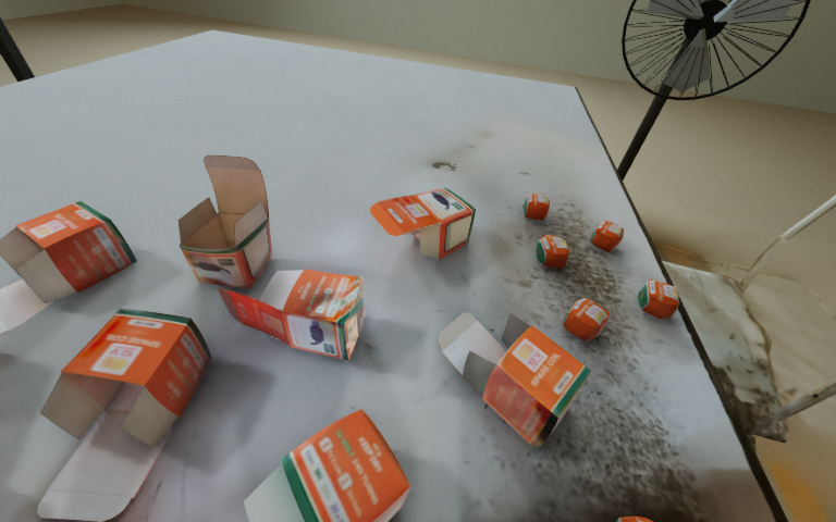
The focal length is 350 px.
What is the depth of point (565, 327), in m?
0.33
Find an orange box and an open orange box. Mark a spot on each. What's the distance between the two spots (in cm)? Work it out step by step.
Orange box: at (323, 314), depth ~ 25.5 cm
Open orange box: at (81, 257), depth ~ 30.2 cm
Offset in the image plane ~ 22.3 cm
Depth offset = 30.2 - 25.5 = 4.7 cm
Straight-line distance = sqrt(offset in the image plane**2 + depth offset**2) = sqrt(22.3**2 + 4.7**2) = 22.8 cm
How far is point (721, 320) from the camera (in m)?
0.80
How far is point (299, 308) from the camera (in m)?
0.26
